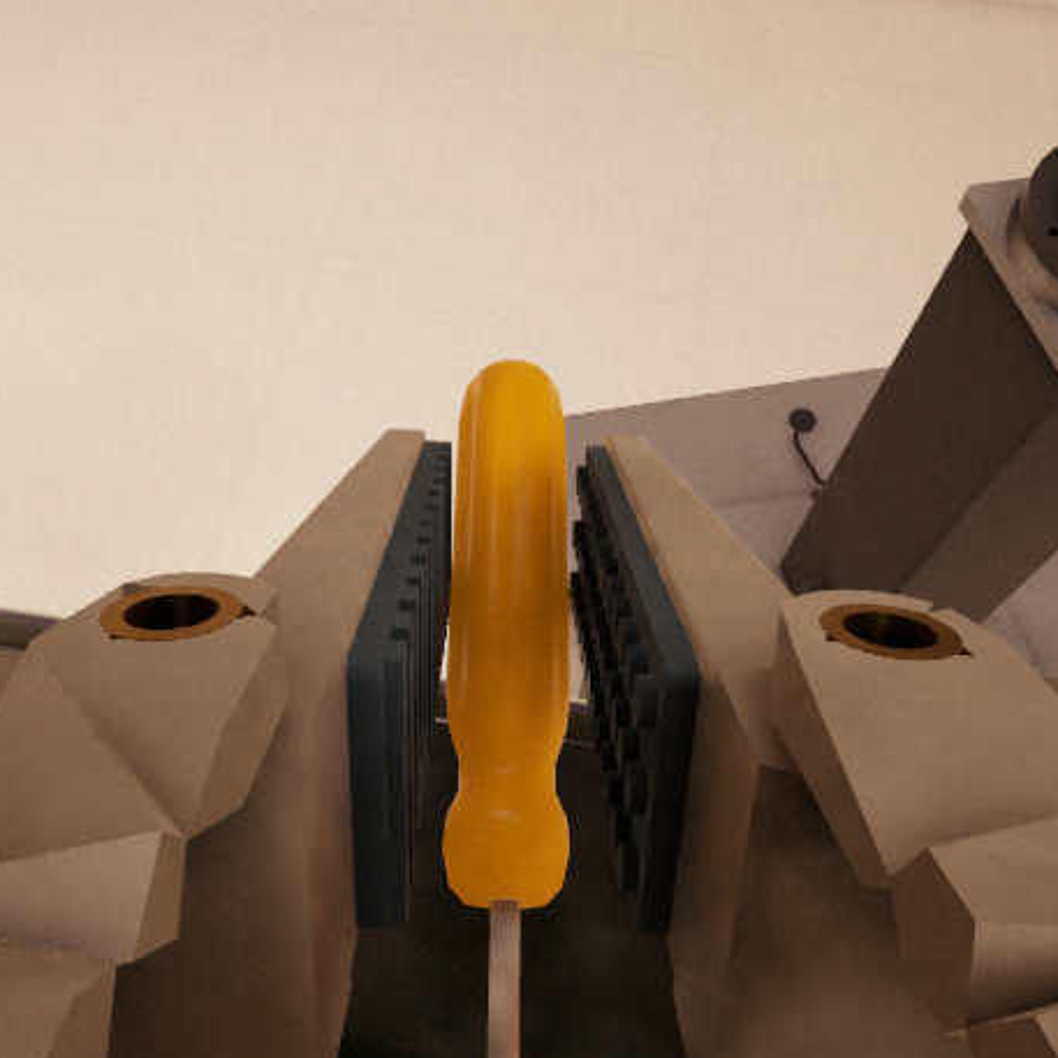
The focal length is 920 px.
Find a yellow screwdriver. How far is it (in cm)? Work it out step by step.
Position in the image: (510, 686)
Endpoints: (446, 875), (564, 875)
Size in the image = 564 − 446 = 118 px
True size ≈ 1.1 cm
Depth = focal length × true size / size in the image = 920 × 1.1 / 118 = 8.6 cm
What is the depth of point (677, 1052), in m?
0.13
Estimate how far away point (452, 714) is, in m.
0.10
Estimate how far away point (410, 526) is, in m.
0.07
